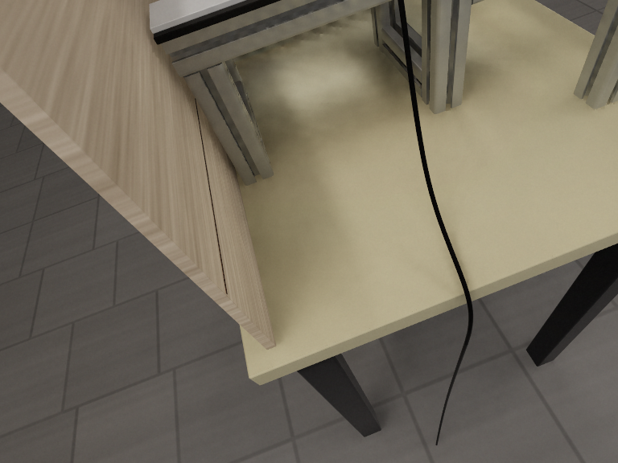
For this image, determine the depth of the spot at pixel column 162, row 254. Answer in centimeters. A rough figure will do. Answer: Approx. 144 cm.
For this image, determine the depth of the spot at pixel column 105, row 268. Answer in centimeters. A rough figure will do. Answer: Approx. 147 cm.
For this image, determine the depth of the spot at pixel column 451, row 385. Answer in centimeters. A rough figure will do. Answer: Approx. 55 cm.
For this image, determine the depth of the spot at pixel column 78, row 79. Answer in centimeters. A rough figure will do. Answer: Approx. 18 cm.
